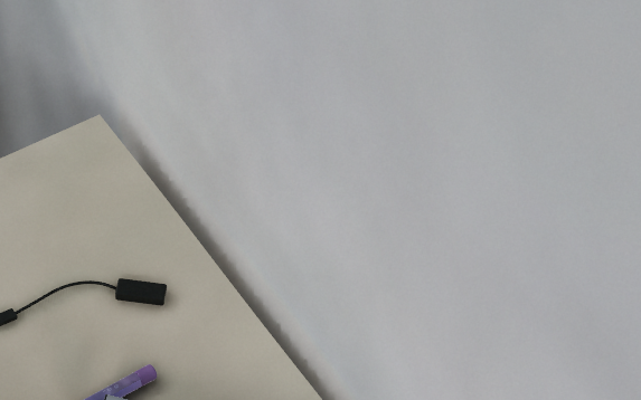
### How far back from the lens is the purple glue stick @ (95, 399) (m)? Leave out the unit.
3.82

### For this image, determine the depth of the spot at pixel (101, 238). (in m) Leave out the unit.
4.01

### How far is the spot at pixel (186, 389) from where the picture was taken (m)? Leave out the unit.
3.86

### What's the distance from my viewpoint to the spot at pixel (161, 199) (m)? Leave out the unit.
4.06

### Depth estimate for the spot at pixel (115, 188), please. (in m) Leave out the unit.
4.06

